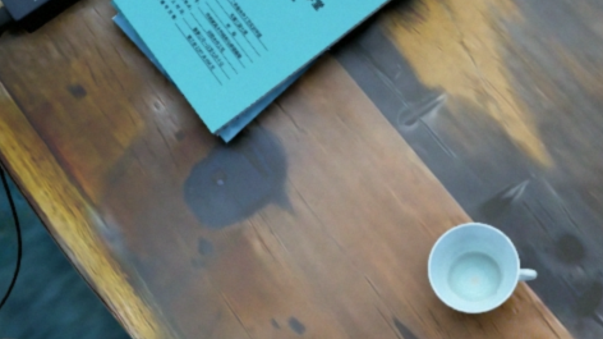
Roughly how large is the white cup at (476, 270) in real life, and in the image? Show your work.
Real size ≈ 8.8 cm
Edges: (446, 231), (501, 303)
Size in pixels = √((501 - 446)² + (303 - 231)²) = 91 px
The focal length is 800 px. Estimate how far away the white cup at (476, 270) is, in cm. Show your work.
Distance = focal length × real size / size in pixels = 800 × 8.8 / 91 = 77.4 cm
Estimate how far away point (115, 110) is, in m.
0.909
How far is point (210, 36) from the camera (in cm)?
89.2
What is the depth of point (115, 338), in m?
1.580
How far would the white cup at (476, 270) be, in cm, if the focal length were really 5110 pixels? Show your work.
Distance = focal length × real size / size in pixels = 5110 × 8.8 / 91 = 494.2 cm
